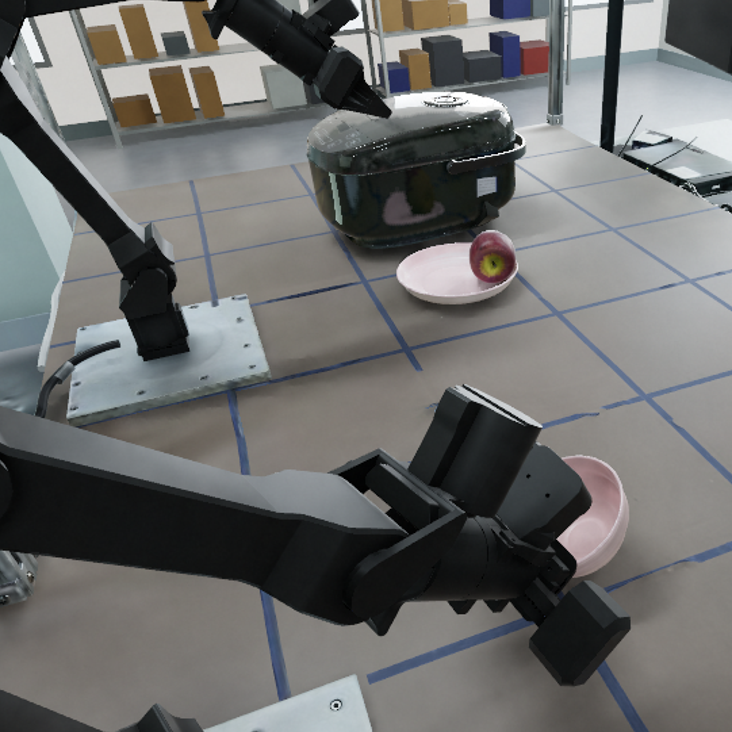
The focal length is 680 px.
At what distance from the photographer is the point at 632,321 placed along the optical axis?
963 mm

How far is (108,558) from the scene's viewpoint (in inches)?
10.36

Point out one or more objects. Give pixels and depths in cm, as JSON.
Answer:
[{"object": "dark red apple", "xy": [493, 248], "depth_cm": 105.8}, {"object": "kitchen appliance", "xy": [367, 168], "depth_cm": 116.3}, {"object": "pink plate", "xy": [448, 279], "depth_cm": 114.0}]

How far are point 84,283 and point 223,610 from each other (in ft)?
2.75

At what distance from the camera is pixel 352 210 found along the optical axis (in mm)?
1209

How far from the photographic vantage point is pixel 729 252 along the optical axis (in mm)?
1109

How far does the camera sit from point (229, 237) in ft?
4.67

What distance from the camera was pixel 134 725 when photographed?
363mm

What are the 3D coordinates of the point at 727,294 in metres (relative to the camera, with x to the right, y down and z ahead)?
(0.562, -0.113, 0.992)

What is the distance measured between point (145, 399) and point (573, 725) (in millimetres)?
664

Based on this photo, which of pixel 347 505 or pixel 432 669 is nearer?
pixel 347 505

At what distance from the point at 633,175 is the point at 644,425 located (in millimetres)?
907

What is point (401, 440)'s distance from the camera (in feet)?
2.66

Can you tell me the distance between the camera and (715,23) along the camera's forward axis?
1.69m

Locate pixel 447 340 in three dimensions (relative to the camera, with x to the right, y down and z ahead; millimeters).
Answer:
(123, -35, 988)

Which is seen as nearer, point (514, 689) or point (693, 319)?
point (514, 689)

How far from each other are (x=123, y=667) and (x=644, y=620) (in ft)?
1.47

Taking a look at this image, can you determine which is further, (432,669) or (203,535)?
(432,669)
